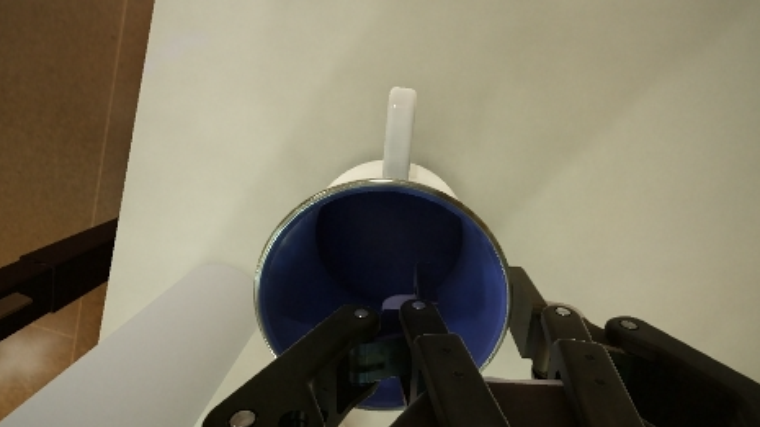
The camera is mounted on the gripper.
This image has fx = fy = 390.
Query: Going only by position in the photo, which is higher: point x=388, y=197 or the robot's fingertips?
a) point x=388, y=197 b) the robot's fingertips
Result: a
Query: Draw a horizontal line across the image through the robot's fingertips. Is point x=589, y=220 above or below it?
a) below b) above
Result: b
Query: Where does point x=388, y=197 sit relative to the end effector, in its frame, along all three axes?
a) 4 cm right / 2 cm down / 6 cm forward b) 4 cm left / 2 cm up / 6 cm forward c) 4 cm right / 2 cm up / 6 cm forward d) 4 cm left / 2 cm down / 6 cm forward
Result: b
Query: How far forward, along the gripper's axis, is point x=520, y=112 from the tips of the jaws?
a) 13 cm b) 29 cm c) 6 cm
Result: c
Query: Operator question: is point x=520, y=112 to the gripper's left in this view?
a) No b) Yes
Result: a
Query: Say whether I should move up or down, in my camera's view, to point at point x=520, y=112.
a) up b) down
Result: a
